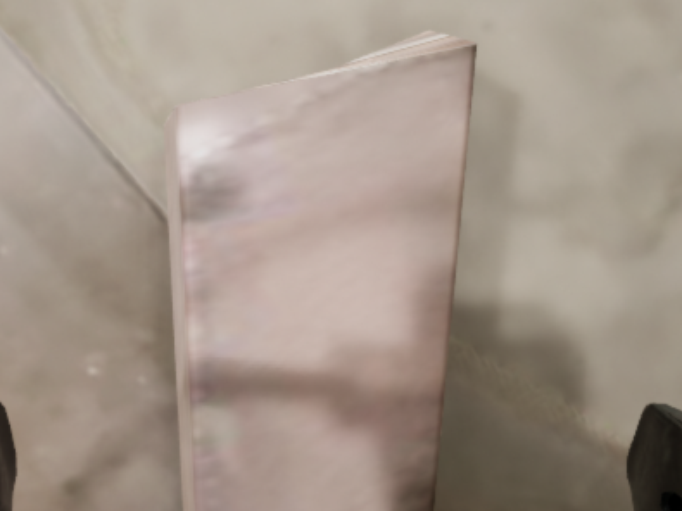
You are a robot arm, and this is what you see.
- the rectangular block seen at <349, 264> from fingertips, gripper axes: right 10 mm; up 7 mm; forward 43 mm
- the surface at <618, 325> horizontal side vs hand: right
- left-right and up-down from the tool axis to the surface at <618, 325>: right 108 mm; down 45 mm
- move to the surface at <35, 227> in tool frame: left 81 mm; down 14 mm; forward 105 mm
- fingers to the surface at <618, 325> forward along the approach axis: 95 mm
